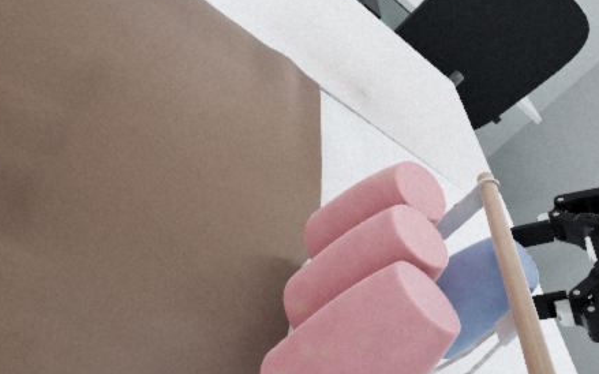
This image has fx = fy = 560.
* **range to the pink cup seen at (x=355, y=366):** 29 centimeters
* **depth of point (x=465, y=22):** 158 centimeters
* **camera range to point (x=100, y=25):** 59 centimeters
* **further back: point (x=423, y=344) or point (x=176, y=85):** point (x=176, y=85)
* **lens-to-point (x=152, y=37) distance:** 64 centimeters
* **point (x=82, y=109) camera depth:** 48 centimeters
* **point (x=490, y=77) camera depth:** 169 centimeters
